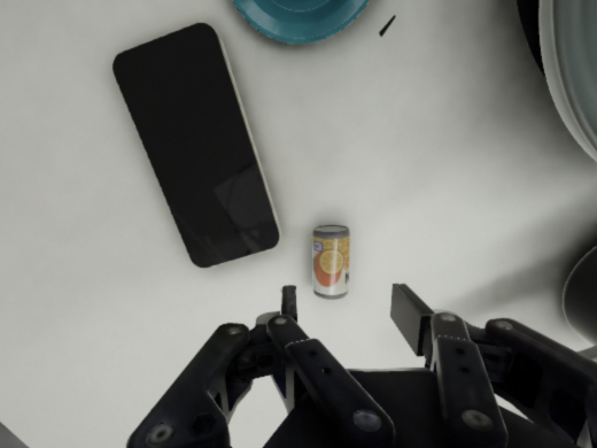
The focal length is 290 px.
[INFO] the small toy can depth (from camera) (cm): 20.4
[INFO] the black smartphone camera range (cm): 19.4
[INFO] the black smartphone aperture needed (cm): 7.3
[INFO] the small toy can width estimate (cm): 2.7
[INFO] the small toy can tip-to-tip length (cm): 5.5
